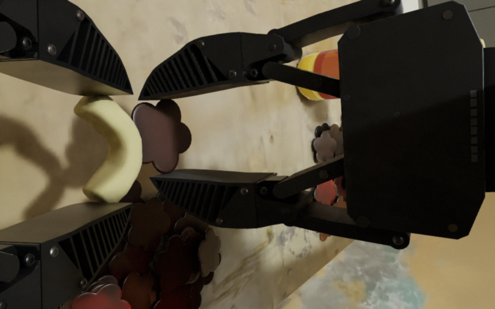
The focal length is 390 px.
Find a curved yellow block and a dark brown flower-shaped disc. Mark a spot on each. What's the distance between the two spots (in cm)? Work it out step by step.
Curved yellow block: at (103, 187), depth ~ 17.5 cm
Dark brown flower-shaped disc: at (148, 221), depth ~ 29.2 cm
Offset across the image ~ 3.7 cm
Depth offset = 29.2 - 17.5 = 11.7 cm
Straight-line distance = sqrt(offset across the image**2 + depth offset**2) = sqrt(3.7**2 + 11.7**2) = 12.3 cm
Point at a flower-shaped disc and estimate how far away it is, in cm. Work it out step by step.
Location: (211, 245)
Opposite edges: (205, 276), (212, 227)
Apparent size = sqrt((212 - 205)**2 + (276 - 227)**2) = 49 px
Actual size ~ 4.0 cm
Depth = focal length * actual size / apparent size = 390 * 4.0 / 49 = 31.8 cm
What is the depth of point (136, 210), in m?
0.28
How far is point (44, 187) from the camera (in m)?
0.24
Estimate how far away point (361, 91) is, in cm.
14.2
